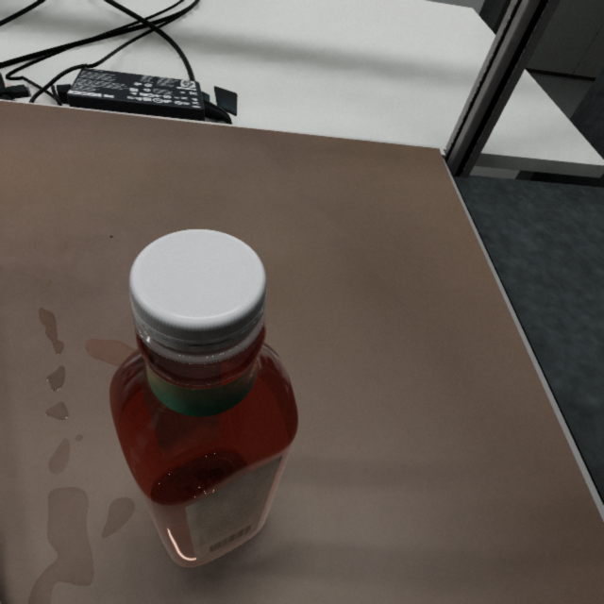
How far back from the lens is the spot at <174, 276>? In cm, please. 12.5 cm
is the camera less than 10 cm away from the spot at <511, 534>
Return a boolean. False
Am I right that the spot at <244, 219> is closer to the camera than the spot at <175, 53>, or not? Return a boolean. True
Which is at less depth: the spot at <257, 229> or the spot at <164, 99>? The spot at <257, 229>
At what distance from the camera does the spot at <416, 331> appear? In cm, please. 44.3 cm
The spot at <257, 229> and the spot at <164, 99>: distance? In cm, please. 26.8 cm
